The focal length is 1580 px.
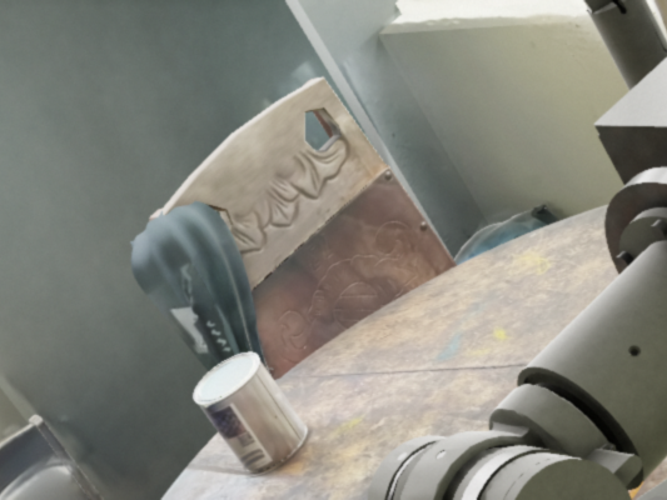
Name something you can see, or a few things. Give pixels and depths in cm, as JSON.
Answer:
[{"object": "silver can", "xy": [260, 446], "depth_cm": 208.1}]

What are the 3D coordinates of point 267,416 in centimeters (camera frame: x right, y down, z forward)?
(-8.7, 21.9, 207.3)

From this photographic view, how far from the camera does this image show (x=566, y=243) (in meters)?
2.207

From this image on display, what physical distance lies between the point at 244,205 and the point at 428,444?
155.1 centimetres

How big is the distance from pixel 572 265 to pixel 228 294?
545 mm

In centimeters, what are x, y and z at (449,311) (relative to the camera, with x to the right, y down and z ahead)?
(16.4, 8.7, 221.6)

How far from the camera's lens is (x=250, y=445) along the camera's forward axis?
2.081 metres

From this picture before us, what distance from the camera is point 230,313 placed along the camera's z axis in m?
2.395

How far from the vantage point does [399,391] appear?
2085 millimetres

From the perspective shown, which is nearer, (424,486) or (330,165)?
(424,486)

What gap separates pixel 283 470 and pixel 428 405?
8.56 inches

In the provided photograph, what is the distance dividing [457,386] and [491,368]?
1.95 inches

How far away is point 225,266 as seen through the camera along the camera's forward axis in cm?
238.4

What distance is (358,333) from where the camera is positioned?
2.313 meters

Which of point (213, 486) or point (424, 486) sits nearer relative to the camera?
point (424, 486)

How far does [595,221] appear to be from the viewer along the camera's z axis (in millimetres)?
2216

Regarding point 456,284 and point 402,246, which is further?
point 402,246

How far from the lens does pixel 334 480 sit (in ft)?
6.514
